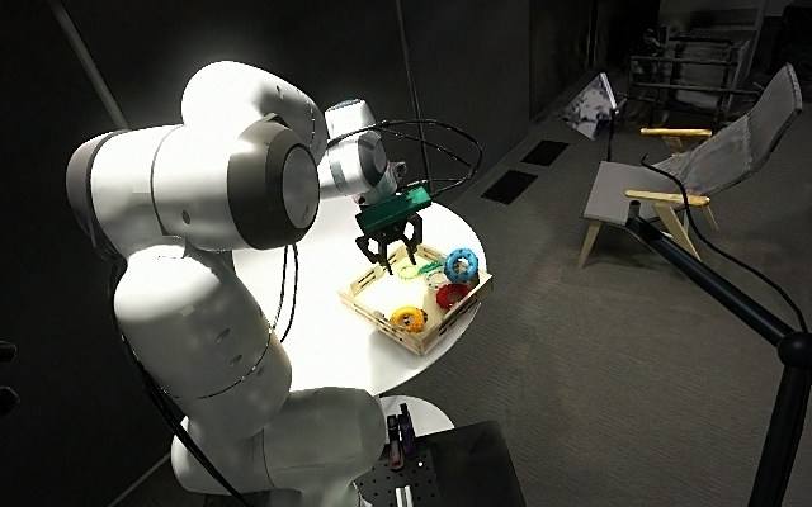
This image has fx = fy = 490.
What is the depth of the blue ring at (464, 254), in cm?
132.6
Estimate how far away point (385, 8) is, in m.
2.461
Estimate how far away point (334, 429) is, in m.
0.546
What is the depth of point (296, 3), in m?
2.074
